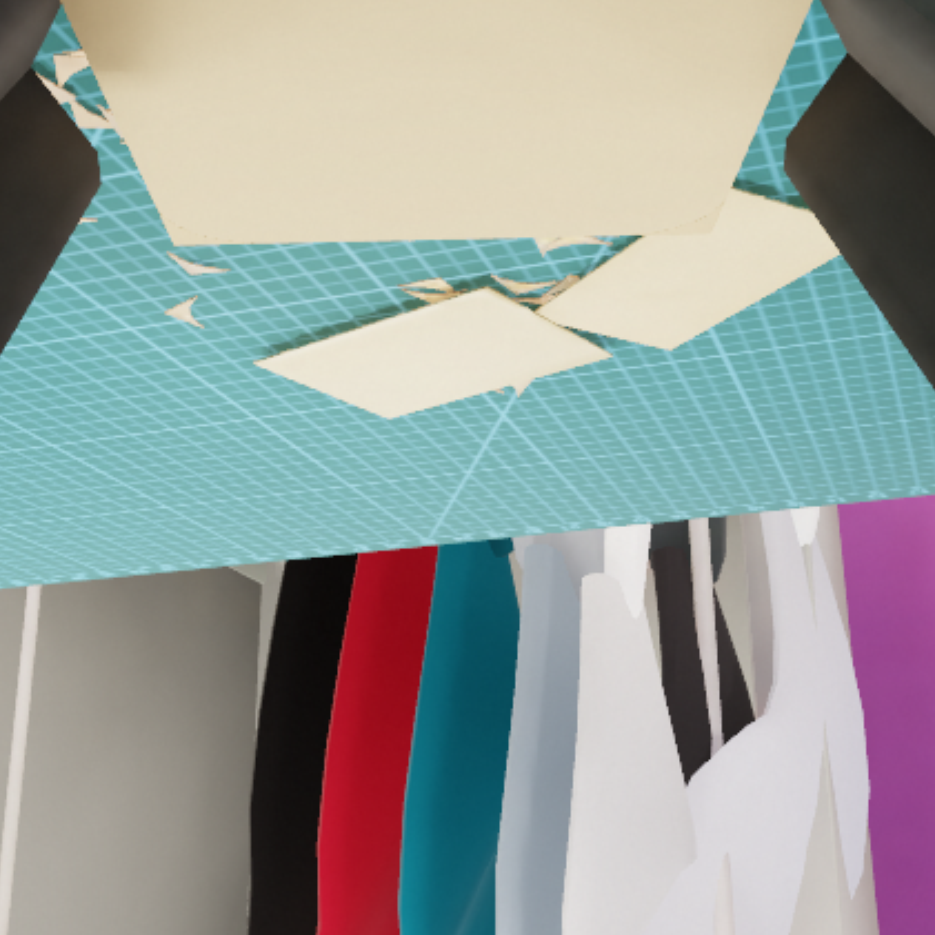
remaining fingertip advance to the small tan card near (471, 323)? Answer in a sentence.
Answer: The approach depth from the fingertips to the small tan card near (471, 323) is about 4.7 inches.
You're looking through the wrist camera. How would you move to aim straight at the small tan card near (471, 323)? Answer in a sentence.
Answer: Getting the TCP in line with the small tan card near (471, 323) takes 0.2 inches to the right and 3.1 inches down.
